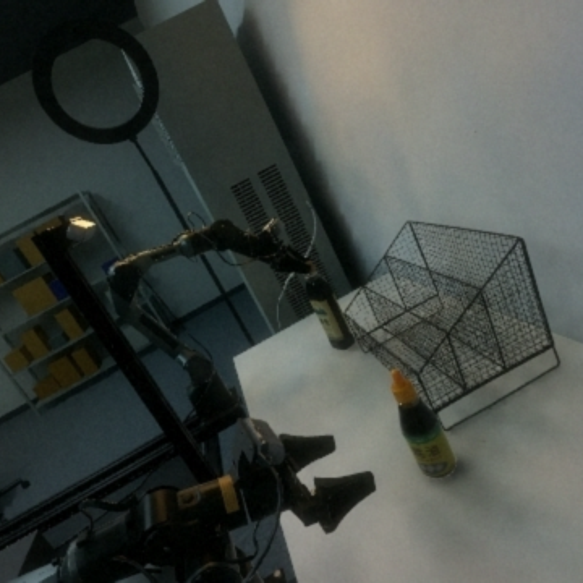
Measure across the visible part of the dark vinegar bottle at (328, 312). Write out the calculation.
Actual size ≈ 21.7 cm
Opposite edges: (310, 273), (346, 349)
Apparent size = √((346 - 310)² + (349 - 273)²) = 84 px
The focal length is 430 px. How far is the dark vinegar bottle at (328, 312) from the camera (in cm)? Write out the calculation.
Depth = focal length · actual size / apparent size = 430 · 21.7 / 84 = 111.1 cm
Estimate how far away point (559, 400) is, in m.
0.646
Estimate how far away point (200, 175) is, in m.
1.417
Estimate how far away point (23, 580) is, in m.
0.455
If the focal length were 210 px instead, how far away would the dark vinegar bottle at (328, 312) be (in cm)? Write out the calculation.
Depth = focal length · actual size / apparent size = 210 · 21.7 / 84 = 54.2 cm
